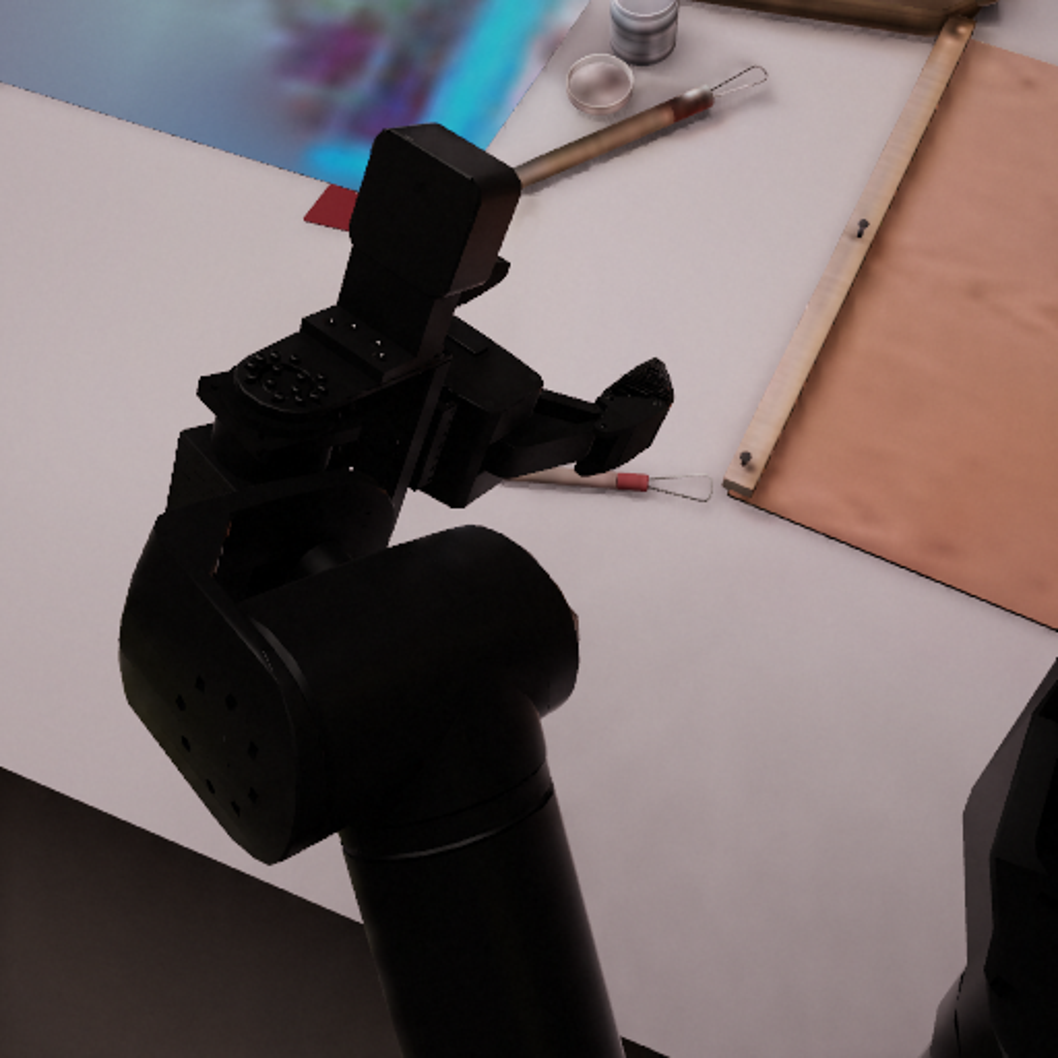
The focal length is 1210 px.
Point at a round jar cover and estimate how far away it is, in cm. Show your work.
Position in the image: (587, 77)
Opposite edges: (566, 84), (634, 84)
Size in the image = 634 − 566 = 68 px
Physical size ≈ 5.6 cm
Distance = focal length × physical size ÷ size in the image = 1210 × 5.6 ÷ 68 = 99.6 cm
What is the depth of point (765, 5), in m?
1.010
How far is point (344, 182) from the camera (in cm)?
97.6
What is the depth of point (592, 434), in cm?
53.4
